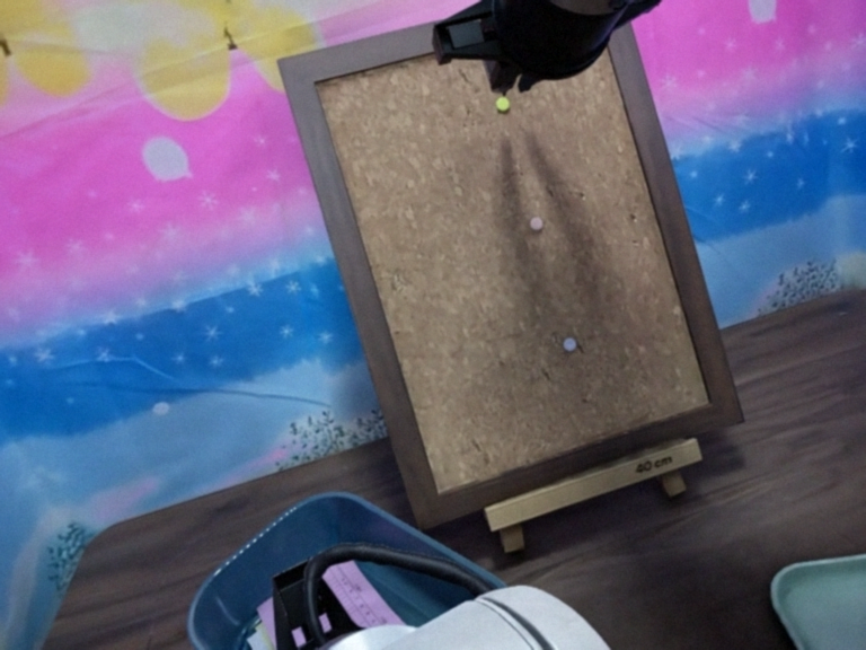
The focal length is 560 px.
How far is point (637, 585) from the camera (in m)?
0.442
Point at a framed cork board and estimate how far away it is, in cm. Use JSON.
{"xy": [395, 201], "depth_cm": 46.6}
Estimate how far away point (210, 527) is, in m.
0.601
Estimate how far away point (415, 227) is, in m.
0.468
